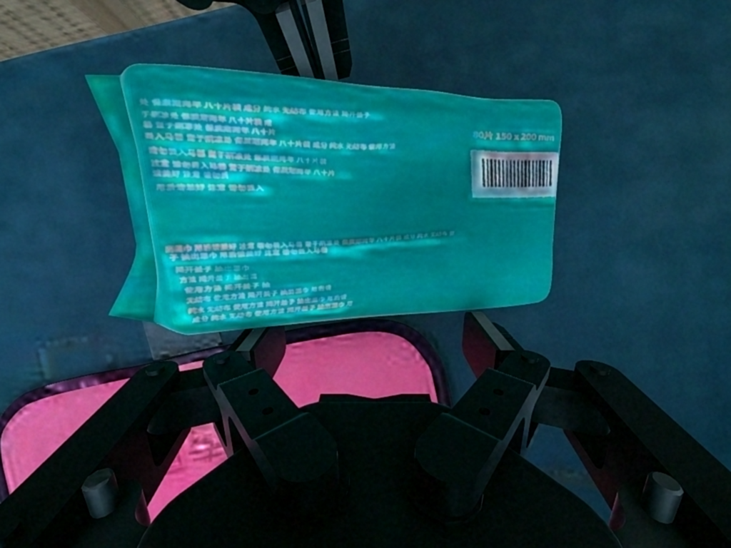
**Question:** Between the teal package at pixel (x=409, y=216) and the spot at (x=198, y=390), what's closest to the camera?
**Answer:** the spot at (x=198, y=390)

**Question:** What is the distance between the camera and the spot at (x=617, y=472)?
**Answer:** 7.5 cm

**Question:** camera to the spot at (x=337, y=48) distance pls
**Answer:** 11.6 cm

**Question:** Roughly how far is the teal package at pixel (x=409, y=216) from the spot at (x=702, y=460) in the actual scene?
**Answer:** 10.1 cm

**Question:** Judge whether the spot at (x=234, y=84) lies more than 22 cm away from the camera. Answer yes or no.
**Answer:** no

